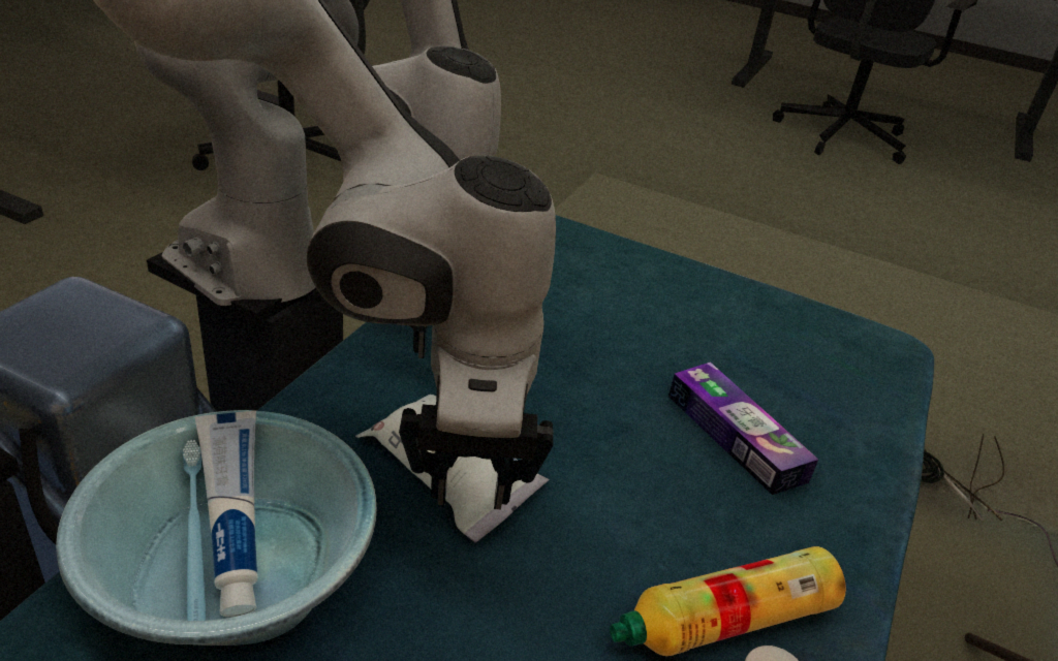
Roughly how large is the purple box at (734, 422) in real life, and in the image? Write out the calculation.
Real size ≈ 19.9 cm
Edge pixels: (678, 371), (803, 484)
Size in pixels = sqrt((803 - 678)^2 + (484 - 371)^2) = 169 px
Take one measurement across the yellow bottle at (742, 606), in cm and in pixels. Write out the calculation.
Real size ≈ 5.8 cm
Edge pixels: (732, 568), (749, 632)
Size in pixels = sqrt((749 - 732)^2 + (632 - 568)^2) = 66 px
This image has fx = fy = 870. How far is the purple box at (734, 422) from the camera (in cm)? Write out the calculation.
Depth = focal length * real size / size in pixels = 870 * 19.9 / 169 = 102.4 cm
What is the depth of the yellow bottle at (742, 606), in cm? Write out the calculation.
Depth = focal length * real size / size in pixels = 870 * 5.8 / 66 = 76.5 cm
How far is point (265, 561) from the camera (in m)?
0.818
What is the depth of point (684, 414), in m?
1.072
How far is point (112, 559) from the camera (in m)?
0.769
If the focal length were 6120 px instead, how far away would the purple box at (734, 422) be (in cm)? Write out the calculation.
Depth = focal length * real size / size in pixels = 6120 * 19.9 / 169 = 720.6 cm
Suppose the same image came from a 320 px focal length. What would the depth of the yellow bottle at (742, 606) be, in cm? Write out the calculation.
Depth = focal length * real size / size in pixels = 320 * 5.8 / 66 = 28.1 cm
